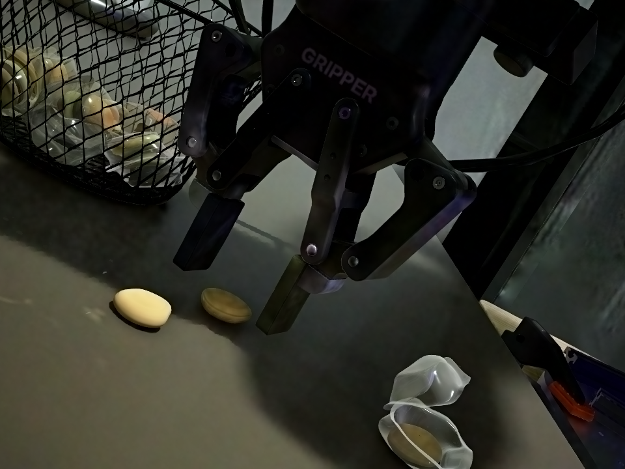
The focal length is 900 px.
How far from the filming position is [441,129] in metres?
1.876

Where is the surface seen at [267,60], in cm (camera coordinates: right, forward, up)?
(-1.9, 38.5, 7.4)

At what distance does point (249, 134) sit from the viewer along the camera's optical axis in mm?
382

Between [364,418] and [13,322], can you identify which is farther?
[364,418]

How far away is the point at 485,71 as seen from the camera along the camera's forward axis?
1843 mm

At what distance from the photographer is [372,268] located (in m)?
0.359

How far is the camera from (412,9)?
0.335 metres

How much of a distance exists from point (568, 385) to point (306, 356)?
0.339m

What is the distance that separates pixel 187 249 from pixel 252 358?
0.059 meters

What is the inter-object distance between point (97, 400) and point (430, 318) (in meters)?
0.318

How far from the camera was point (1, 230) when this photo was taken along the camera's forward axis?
37.0 centimetres

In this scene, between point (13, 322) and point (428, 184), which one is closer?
point (13, 322)

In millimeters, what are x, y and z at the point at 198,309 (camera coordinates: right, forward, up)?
(-50, 400, -33)

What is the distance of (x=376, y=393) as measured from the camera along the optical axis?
16.47 inches

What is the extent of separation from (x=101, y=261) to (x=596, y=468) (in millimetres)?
380

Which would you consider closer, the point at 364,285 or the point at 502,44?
the point at 502,44

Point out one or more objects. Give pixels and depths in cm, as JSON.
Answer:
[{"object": "smooth rounded disc", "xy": [152, 304], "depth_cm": 35.9}, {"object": "yellowish rounded disc", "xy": [228, 312], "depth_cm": 39.7}, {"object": "clear plastic wrapper", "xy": [415, 396], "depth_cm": 36.0}]

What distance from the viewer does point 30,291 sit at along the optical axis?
0.335m
